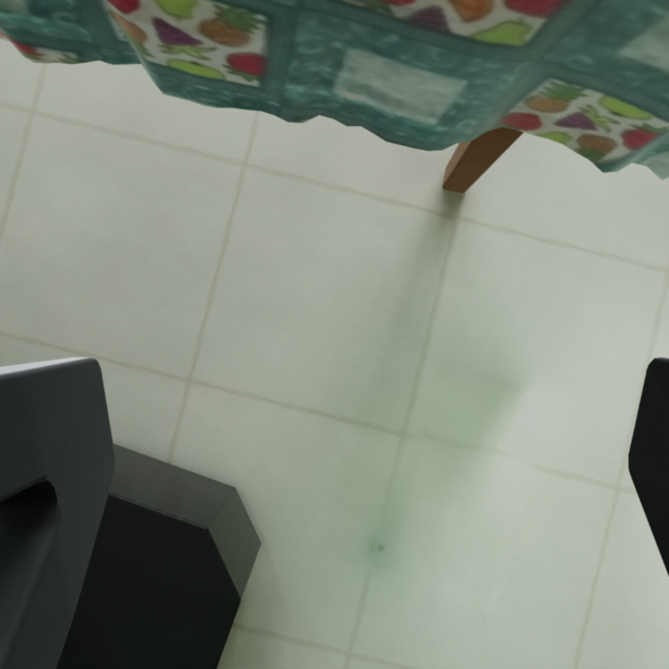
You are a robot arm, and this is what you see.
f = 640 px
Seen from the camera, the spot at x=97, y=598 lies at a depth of 27.7 in.
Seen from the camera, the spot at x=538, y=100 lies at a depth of 13.5 in.
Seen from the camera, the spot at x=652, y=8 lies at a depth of 9.6 in.
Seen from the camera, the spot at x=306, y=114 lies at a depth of 14.9 in.
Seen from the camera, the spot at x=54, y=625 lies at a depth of 2.3 in.
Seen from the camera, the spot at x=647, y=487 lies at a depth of 2.7 in.
